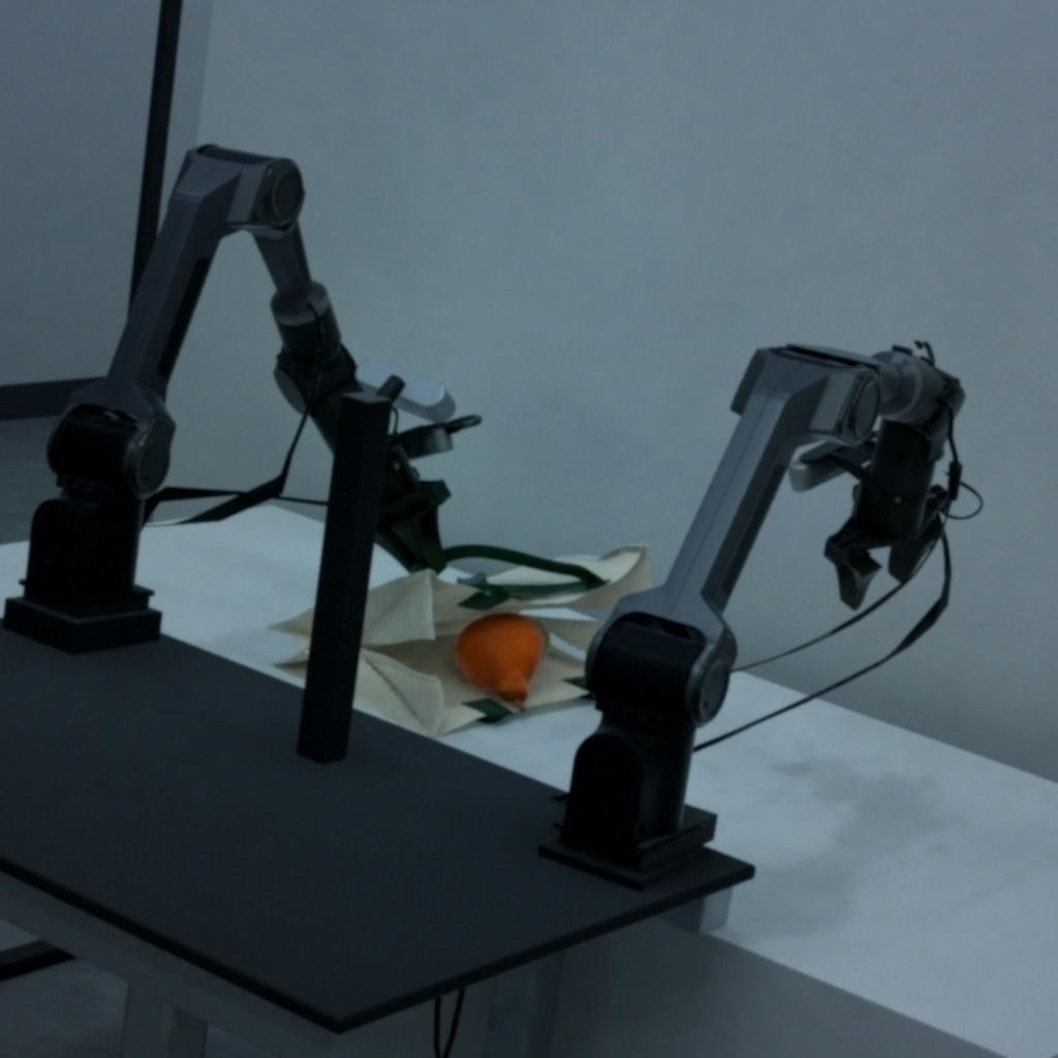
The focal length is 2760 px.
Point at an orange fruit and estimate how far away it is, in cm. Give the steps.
Location: (505, 641)
Edges: (455, 643), (537, 668)
Apparent size = √((537 - 455)² + (668 - 643)²) = 86 px
Physical size ≈ 8.2 cm
Distance = focal length · physical size / apparent size = 2760 · 8.2 / 86 = 263.2 cm
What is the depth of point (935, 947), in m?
2.21
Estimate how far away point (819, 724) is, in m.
2.76
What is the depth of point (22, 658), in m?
2.35
